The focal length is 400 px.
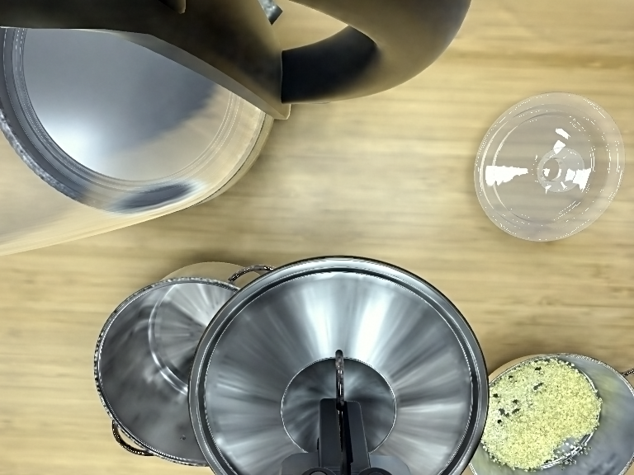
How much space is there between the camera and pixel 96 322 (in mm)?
286

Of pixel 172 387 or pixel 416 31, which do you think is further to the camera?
pixel 172 387

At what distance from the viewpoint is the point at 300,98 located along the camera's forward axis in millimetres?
198

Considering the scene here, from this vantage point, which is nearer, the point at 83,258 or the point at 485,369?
the point at 485,369

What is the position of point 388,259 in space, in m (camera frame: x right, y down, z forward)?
(0.049, 0.015, 0.274)

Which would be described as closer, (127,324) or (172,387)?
(127,324)

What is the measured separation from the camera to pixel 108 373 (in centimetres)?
23.9

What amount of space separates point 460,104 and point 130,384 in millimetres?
277

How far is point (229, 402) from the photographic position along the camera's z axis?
161 millimetres

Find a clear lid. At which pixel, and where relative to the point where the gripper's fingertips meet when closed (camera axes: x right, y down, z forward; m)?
(570, 166), offset (0.138, -0.113, 0.075)

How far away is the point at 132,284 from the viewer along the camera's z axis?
280 mm

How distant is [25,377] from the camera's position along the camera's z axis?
0.971ft

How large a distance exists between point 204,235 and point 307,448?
0.522 ft

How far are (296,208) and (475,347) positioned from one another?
0.488 feet

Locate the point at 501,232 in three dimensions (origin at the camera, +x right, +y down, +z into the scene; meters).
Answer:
(0.124, -0.004, 0.269)

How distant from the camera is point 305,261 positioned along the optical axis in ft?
0.50

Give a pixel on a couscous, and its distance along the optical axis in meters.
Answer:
(551, 381), 0.285 meters

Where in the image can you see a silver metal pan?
[607, 439]

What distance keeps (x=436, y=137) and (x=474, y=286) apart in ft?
0.35

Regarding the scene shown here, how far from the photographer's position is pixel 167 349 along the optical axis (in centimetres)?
28.8
